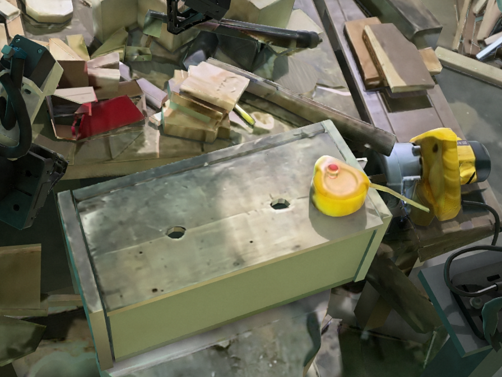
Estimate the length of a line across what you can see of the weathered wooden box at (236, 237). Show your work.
True size ≈ 33.1 cm
Edge pixels: (76, 282), (381, 198)
Apparent size = √((381 - 76)² + (282 - 198)²) = 316 px
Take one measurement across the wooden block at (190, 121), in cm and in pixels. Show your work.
True size ≈ 9.2 cm
Edge pixels: (162, 116), (230, 128)
Apparent size = √((230 - 162)² + (128 - 116)²) = 69 px
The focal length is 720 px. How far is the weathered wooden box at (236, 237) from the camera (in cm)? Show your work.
Distance = focal length · true size / apparent size = 720 · 33.1 / 316 = 75.4 cm
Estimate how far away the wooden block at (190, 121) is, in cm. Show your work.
Distance = focal length · true size / apparent size = 720 · 9.2 / 69 = 96.0 cm
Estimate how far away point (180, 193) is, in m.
0.76
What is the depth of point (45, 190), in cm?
59.6
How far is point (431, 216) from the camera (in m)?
1.28
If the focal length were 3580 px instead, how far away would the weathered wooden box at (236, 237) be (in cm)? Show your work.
Distance = focal length · true size / apparent size = 3580 · 33.1 / 316 = 375.0 cm
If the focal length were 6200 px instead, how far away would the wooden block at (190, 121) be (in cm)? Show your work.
Distance = focal length · true size / apparent size = 6200 · 9.2 / 69 = 826.7 cm
